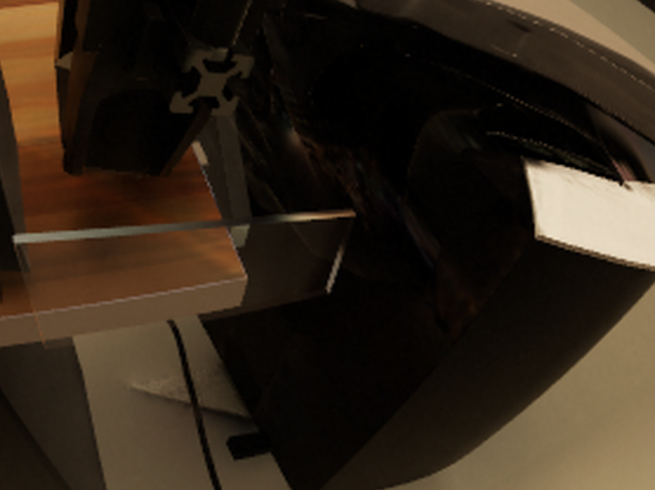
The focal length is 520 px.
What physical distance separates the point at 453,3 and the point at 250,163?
203 millimetres

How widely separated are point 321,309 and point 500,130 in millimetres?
221

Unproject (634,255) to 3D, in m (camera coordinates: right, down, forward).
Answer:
(0.163, 0.009, 0.246)

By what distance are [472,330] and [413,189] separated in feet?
0.307

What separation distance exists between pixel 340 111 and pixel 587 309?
0.228m

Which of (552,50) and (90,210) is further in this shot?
(552,50)

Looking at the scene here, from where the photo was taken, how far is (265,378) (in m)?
0.570

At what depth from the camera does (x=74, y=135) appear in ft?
0.276

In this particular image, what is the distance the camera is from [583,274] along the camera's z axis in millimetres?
298

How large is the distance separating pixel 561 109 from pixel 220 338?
1.666 ft

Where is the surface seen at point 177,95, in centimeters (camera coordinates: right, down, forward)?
(-1.9, -2.0, 6.5)

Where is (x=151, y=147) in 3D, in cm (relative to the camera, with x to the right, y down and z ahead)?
(-3.6, -2.0, 10.3)

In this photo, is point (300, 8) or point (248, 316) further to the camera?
point (248, 316)

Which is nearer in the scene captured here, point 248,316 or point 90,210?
point 90,210

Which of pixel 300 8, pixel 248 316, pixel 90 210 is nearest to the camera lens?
pixel 90 210

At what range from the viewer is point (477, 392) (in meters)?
0.402

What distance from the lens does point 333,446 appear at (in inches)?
18.69

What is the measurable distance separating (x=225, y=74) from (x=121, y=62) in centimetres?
2.1

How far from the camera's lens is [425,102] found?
258 mm

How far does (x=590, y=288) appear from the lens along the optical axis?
0.320 meters

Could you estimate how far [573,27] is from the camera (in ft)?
1.558

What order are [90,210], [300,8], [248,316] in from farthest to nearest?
[248,316]
[300,8]
[90,210]

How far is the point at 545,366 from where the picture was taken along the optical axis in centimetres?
41.8
